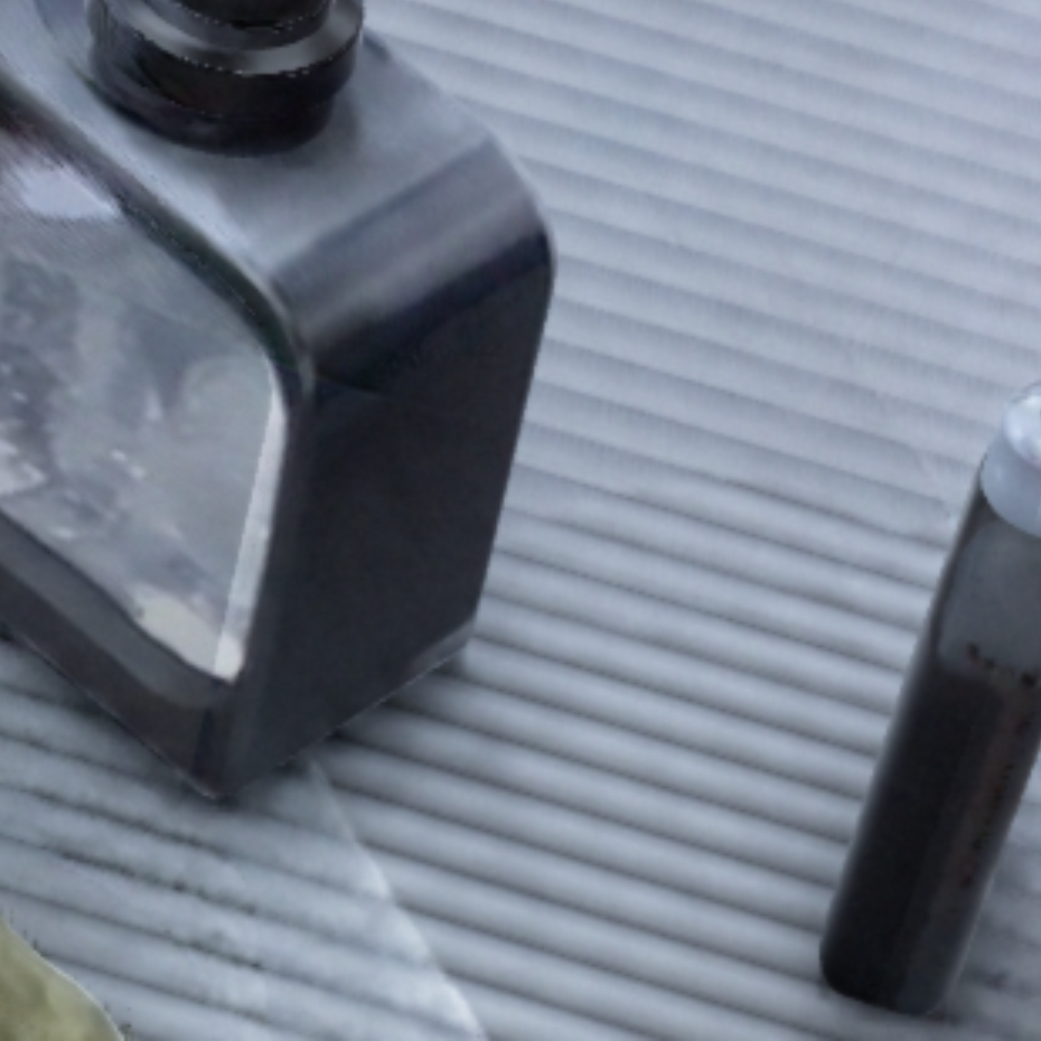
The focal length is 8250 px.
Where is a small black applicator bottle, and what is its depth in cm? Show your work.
Position in the image: (1025, 582)
Endpoints: (890, 716), (1034, 766)
Apparent span = sqrt((1034 - 890)^2 + (766 - 716)^2) = 152 px
Actual span: about 2.3 cm
Distance = focal length * actual span / apparent span = 8250 * 2.3 / 152 = 124.8 cm
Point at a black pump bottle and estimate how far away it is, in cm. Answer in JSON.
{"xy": [300, 364], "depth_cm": 123.4}
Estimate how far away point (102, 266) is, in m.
1.257
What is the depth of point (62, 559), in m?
1.298
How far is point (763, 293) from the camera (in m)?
1.408
